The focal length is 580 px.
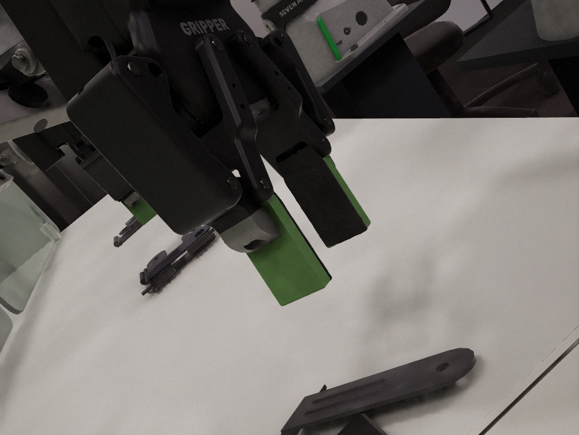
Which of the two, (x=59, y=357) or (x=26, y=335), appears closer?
(x=59, y=357)

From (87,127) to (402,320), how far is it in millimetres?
197

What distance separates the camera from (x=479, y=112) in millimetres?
1990

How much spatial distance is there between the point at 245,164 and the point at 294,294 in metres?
0.054

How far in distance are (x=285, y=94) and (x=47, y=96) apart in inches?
4.94

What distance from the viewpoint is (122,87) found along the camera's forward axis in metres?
0.175

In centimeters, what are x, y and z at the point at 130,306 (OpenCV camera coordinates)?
(-18.3, 10.3, 66.5)

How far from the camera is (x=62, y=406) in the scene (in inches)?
21.29

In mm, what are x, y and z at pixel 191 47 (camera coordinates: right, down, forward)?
(-37, -64, 218)

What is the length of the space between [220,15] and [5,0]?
0.088 meters

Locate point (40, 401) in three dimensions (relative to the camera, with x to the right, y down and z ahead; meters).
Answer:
(-0.255, 0.189, 0.593)

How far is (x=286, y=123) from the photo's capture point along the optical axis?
257 millimetres

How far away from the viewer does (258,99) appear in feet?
0.792

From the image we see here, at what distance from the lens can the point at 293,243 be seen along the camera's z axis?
21.3 centimetres

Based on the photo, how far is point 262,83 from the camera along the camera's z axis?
0.809 ft

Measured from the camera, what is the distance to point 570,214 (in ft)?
0.963

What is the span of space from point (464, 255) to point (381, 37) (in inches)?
27.14

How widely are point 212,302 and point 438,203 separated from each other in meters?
0.224

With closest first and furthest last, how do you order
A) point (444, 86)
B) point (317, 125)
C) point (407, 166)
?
point (317, 125) → point (407, 166) → point (444, 86)

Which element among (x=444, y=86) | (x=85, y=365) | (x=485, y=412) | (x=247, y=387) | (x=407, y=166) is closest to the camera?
(x=485, y=412)

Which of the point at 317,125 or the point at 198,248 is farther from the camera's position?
the point at 198,248

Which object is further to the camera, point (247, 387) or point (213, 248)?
point (213, 248)

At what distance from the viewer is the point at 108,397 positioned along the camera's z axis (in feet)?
1.600
